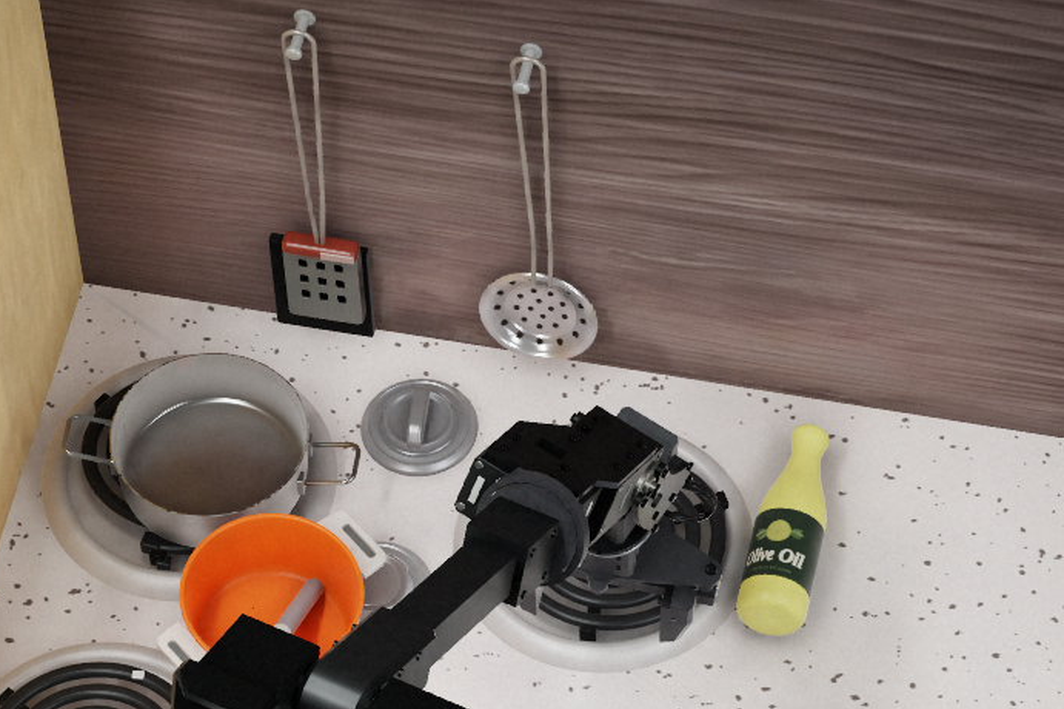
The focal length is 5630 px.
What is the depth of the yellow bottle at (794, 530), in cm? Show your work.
Physical span ≈ 3.3 cm
Edge pixels: (754, 521), (823, 537)
Apparent span = √((823 − 754)² + (537 − 521)²) = 71 px
Distance from the camera = focal length × physical span / apparent span = 5630 × 3.3 / 71 = 261.7 cm
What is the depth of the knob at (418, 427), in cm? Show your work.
Physical span ≈ 5.6 cm
Edge pixels: (360, 427), (478, 427)
Apparent span = 478 − 360 = 118 px
Distance from the camera = focal length × physical span / apparent span = 5630 × 5.6 / 118 = 267.2 cm
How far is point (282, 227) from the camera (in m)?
2.666
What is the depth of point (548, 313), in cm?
265.9
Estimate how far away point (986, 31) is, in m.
2.424
